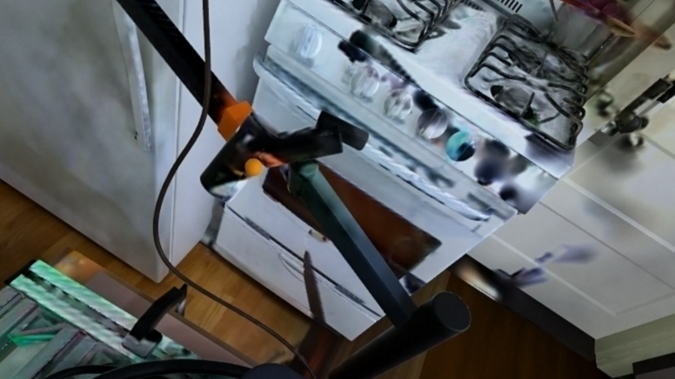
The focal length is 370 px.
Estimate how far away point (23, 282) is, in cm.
40.1
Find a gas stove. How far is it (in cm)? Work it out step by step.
Pixel: (496, 36)
Endpoints: (487, 45), (582, 106)
Size in the image = sqrt((582 - 487)^2 + (106 - 45)^2) = 113 px
True size: about 23.6 cm
Distance = focal length * true size / size in the image = 370 * 23.6 / 113 = 77.3 cm
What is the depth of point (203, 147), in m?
0.91
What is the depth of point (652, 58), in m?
0.92
